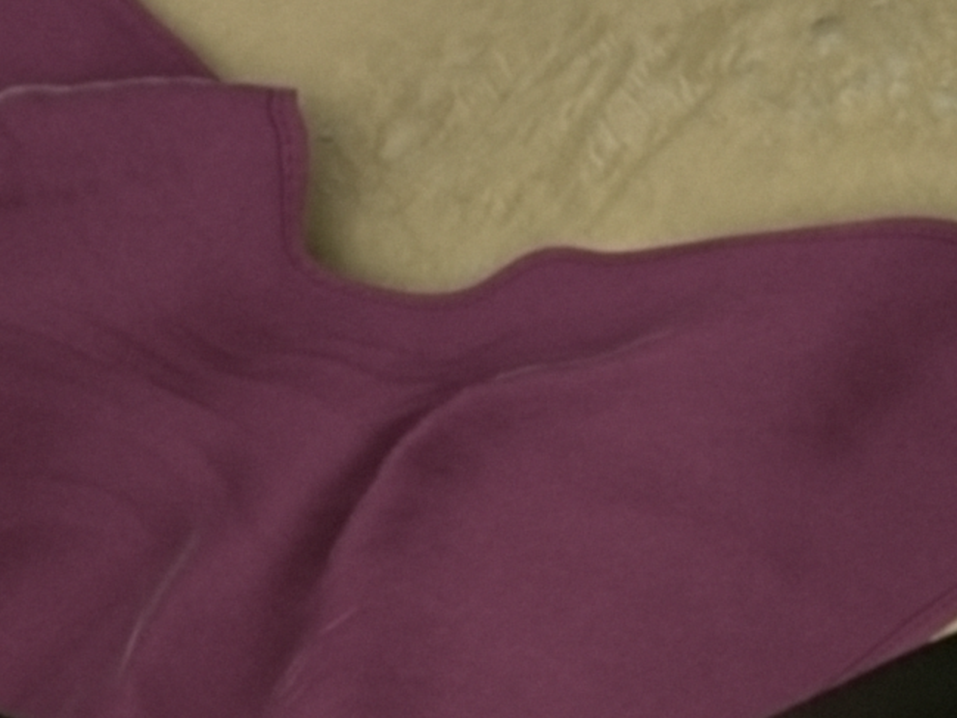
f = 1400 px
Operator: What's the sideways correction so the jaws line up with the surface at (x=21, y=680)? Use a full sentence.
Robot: The side offset from the fingertips to the surface at (x=21, y=680) works out to 8.4 centimetres to the left.
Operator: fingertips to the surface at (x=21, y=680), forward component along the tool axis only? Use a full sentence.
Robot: In the gripper's forward direction, the gap from the tips to the surface at (x=21, y=680) measures 15.6 centimetres.
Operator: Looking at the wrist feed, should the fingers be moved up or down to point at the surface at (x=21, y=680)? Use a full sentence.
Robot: To line up on the surface at (x=21, y=680), the camera view shows the gripper should go down.
